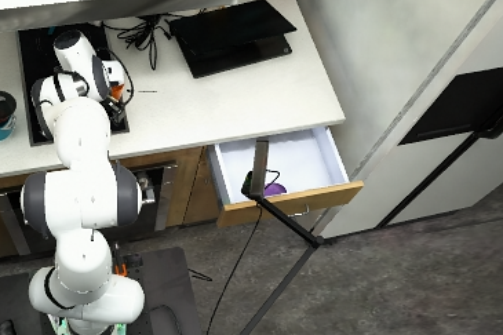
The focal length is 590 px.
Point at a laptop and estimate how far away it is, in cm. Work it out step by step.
Pixel: (230, 36)
Edges: (180, 50), (290, 22)
Size in pixels = sqrt((290 - 180)^2 + (50 - 22)^2) = 114 px
True size: about 37.1 cm
Depth = focal length * true size / size in pixels = 590 * 37.1 / 114 = 192.0 cm
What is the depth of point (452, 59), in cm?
144.8
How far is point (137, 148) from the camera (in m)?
1.79
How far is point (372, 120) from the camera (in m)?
1.86
